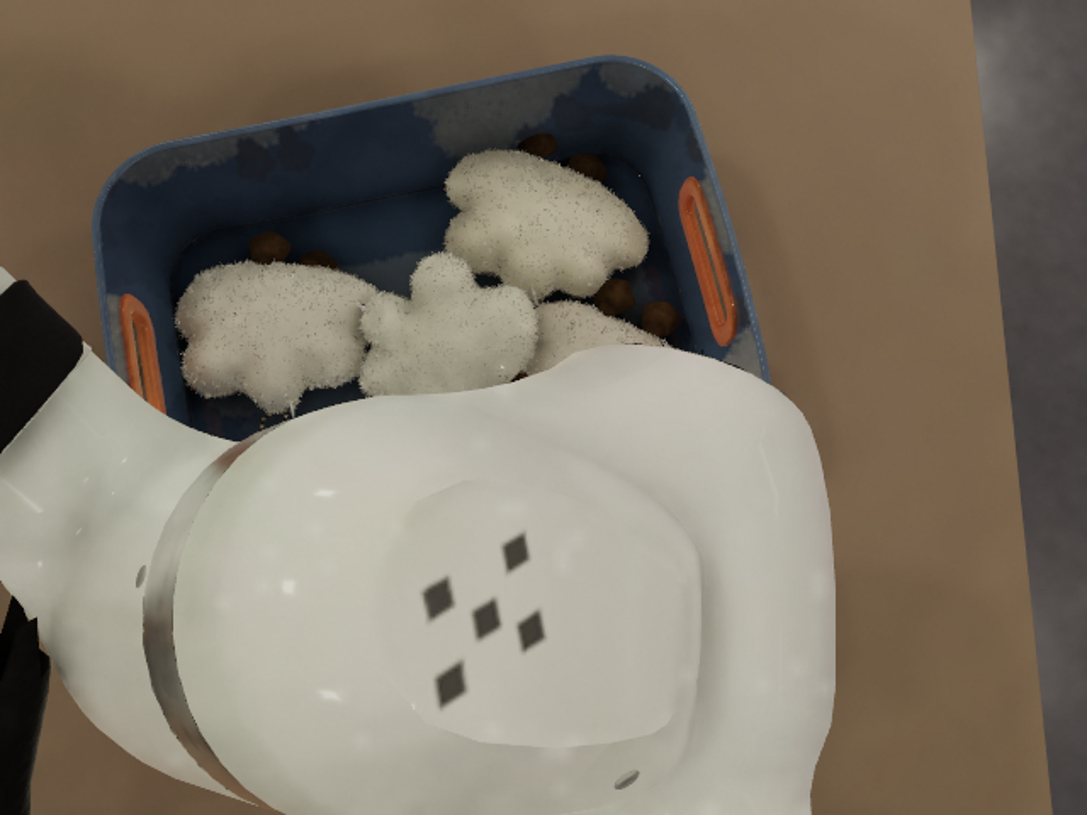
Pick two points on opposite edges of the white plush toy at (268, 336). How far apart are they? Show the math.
Actual size ≈ 8.4 cm
Edge pixels: (238, 395), (314, 251)
Size in pixels = √((314 − 238)² + (395 − 251)²) = 163 px
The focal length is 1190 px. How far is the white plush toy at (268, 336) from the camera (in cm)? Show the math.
Depth = focal length × actual size ÷ size in pixels = 1190 × 8.4 ÷ 163 = 61.3 cm
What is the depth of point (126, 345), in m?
0.535
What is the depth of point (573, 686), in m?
0.240
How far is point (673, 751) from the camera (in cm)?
26.2
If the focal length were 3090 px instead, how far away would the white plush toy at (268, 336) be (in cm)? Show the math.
Depth = focal length × actual size ÷ size in pixels = 3090 × 8.4 ÷ 163 = 159.2 cm
